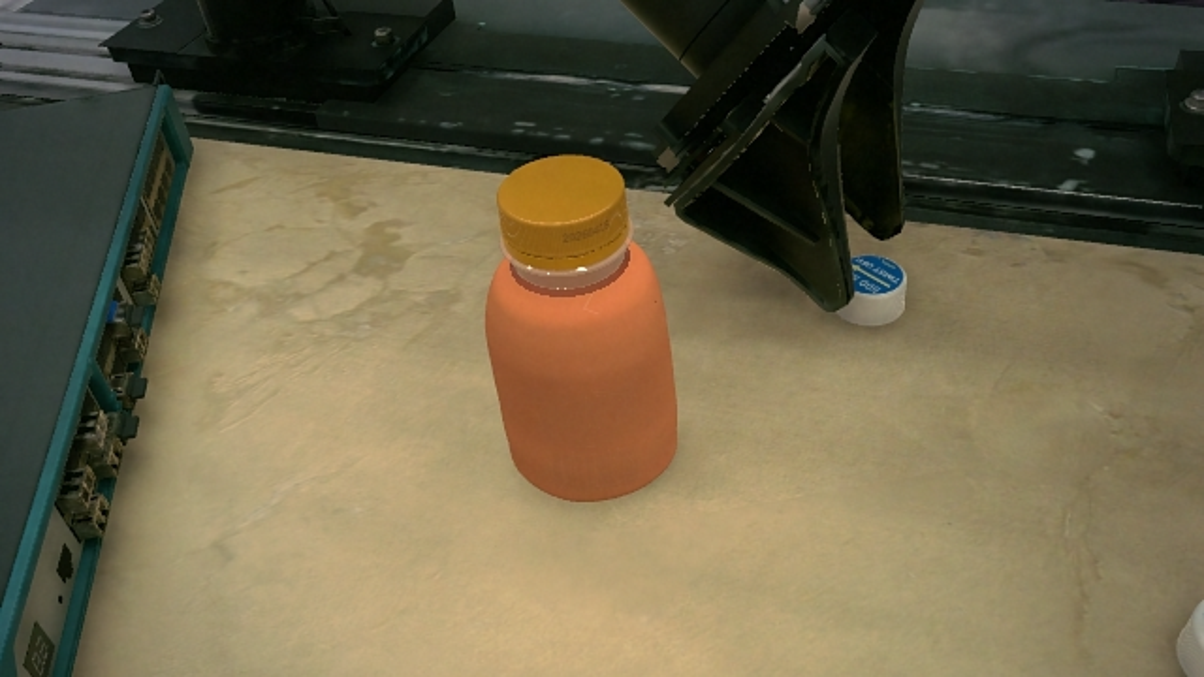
From the camera, how far is the orange bottle near (586, 446)? Answer in centimeters. Number only.
34.3
Test: the orange bottle near (586, 446) width greater than 7.6 cm? Reply YES or NO.
NO
Looking at the picture, what's the actual width of the orange bottle cap near (529, 204)? Answer in centimeters. Number only.
3.9
